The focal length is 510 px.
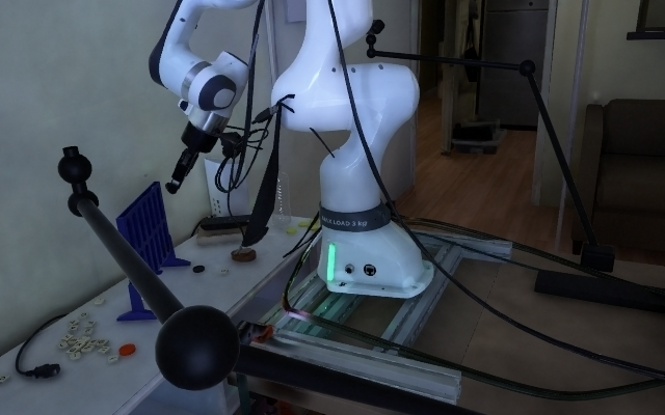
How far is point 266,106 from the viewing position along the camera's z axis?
1.954 metres

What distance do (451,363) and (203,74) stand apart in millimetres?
735

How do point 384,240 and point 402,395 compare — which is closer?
point 402,395

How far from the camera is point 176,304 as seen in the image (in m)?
0.301

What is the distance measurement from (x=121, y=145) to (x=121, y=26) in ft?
1.007

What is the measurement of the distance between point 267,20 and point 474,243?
1.212 meters

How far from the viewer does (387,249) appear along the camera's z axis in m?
0.906

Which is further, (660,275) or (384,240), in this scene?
(660,275)

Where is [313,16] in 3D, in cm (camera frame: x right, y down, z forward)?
(-3.1, -31.1, 83.3)

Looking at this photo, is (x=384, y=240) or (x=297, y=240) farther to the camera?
(x=297, y=240)

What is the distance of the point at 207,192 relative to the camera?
170.3cm

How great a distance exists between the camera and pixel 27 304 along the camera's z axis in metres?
1.182

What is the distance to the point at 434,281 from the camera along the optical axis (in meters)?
0.962

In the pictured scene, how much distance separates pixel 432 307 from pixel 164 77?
2.357 feet

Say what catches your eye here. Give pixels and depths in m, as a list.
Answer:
- brown kalimba (245, 252): 1.429 m
- black power cable (50, 370): 0.984 m
- black remote (215, 222): 1.557 m

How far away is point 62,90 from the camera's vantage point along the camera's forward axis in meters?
1.201

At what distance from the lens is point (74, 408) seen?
2.980ft

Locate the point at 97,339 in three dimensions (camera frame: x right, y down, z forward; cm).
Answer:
(-50.1, 28.2, 109.3)
